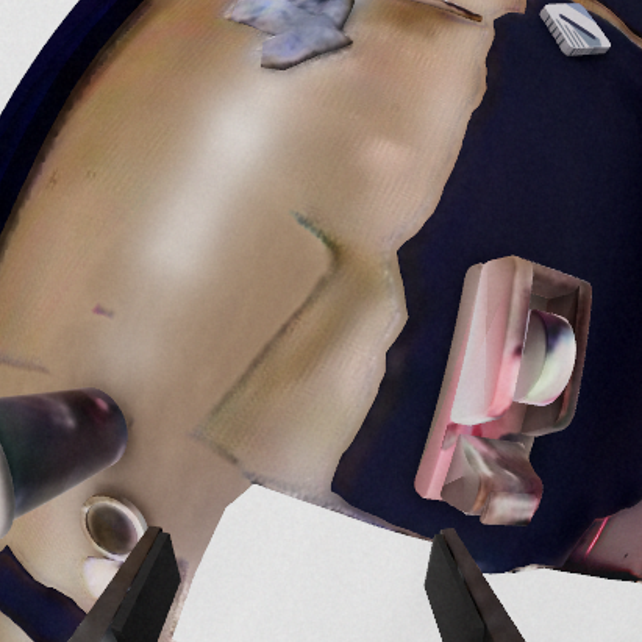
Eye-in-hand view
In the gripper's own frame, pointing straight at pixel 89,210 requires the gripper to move up.
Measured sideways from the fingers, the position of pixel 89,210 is 15 cm left.
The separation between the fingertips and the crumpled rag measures 35 cm.
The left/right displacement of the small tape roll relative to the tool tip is 13 cm left.
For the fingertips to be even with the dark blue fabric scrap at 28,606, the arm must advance 8 cm.
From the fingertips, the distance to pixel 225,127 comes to 26 cm.
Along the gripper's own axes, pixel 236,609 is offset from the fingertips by 5 cm left, 15 cm down and 9 cm forward.
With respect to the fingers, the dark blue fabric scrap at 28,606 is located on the left.
